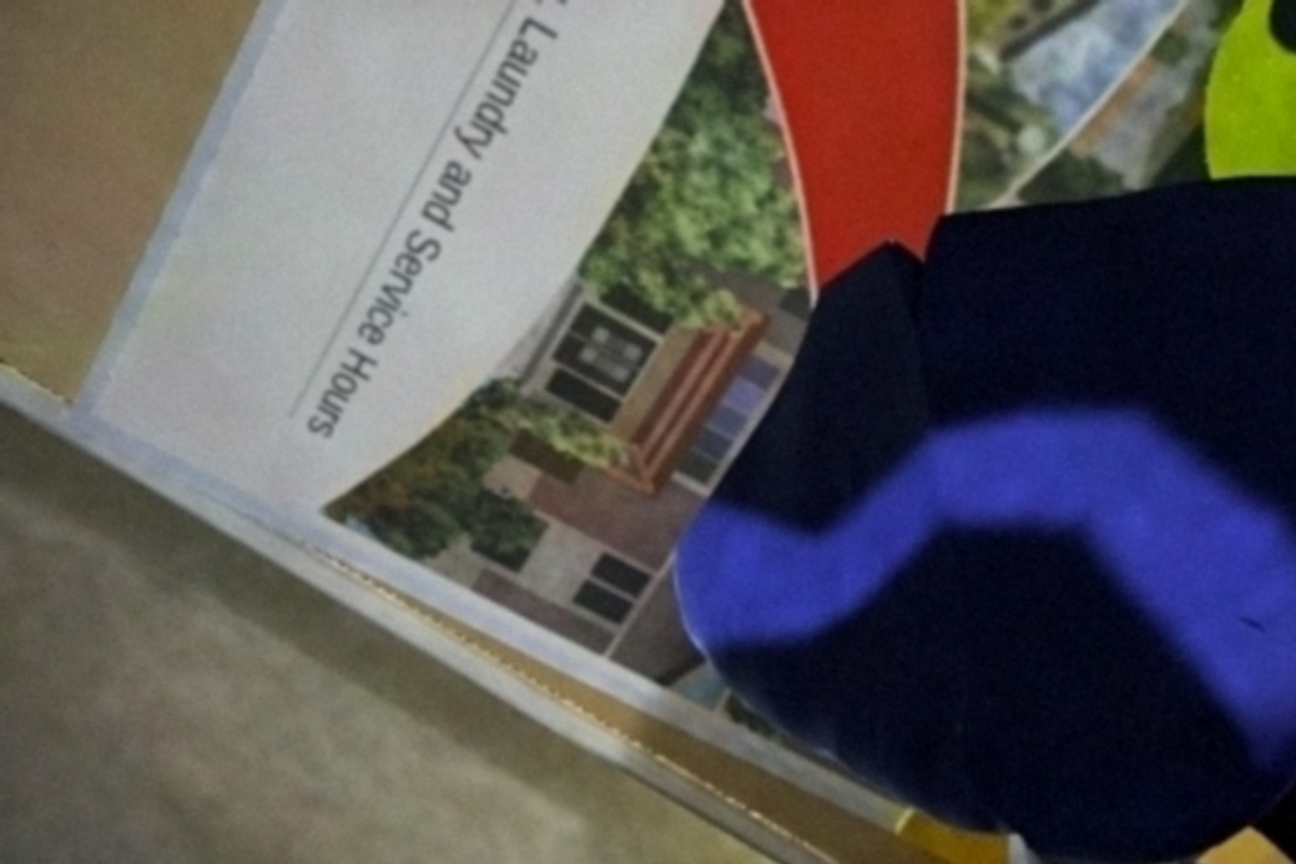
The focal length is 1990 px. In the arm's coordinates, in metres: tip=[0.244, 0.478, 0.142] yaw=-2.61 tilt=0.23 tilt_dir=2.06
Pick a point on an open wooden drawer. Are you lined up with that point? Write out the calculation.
Open wooden drawer: at (66, 99)
Spot straight below the gripper: (1063, 112)
Offset right in the picture ≈ -0.174 m
Offset up in the picture ≈ -0.001 m
Picture right, in the arm's axes = (cos(yaw), sin(yaw)) = (cos(-2.61), sin(-2.61)) = (-0.862, -0.507)
Picture up, in the arm's axes = (-sin(yaw), cos(yaw)) = (0.507, -0.862)
Move = offset right × picture right + offset up × picture up = -0.174 × (-0.862, -0.507) + (-0.001) × (0.507, -0.862) = (0.149, 0.089) m
New position = tip + move = (0.244, 0.478) + (0.149, 0.089) = (0.393, 0.567) m
Distance to move = √(0.149² + 0.089²) = 0.174 m
Lined up (within 0.02 m)? 0.174 ≥ 0.02, so no
